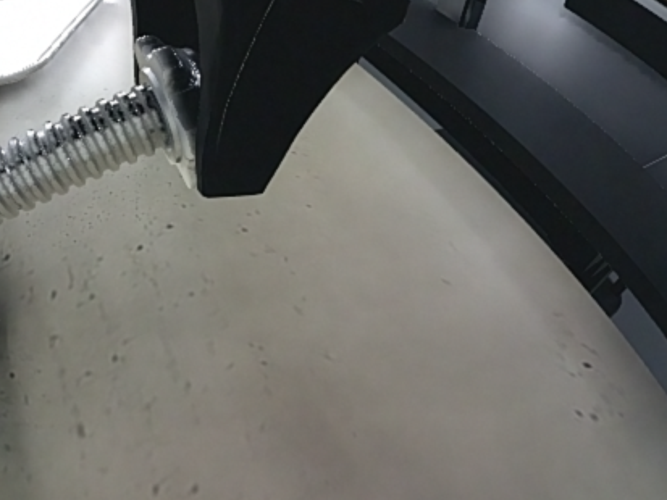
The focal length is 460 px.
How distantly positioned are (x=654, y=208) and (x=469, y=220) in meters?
0.116

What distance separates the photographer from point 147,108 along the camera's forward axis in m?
0.128

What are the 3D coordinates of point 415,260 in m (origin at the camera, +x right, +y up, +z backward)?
(0.037, -0.005, -0.201)

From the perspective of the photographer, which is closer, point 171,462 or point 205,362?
point 171,462

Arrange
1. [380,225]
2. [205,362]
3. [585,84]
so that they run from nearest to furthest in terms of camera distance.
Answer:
[205,362] < [380,225] < [585,84]

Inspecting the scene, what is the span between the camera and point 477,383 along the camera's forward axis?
0.168m

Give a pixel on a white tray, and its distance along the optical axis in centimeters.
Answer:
[25, 41], 26.0 centimeters

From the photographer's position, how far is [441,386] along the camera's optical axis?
0.538 feet

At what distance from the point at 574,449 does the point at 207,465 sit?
13.8 centimetres

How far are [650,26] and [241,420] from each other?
68.9 centimetres

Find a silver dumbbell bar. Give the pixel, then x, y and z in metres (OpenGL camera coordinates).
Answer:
(76, 154), at (-0.077, 0.029, -0.120)

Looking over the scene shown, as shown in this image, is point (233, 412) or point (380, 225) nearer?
point (233, 412)

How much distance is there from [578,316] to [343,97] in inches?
7.37

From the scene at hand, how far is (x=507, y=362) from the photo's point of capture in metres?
0.176

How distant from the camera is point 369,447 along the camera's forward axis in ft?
0.472

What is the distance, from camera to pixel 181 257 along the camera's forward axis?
0.177m

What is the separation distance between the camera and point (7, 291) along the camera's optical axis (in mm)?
148

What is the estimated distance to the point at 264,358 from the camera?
157 millimetres

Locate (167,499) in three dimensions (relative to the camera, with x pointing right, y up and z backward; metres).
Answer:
(-0.048, -0.077, -0.119)
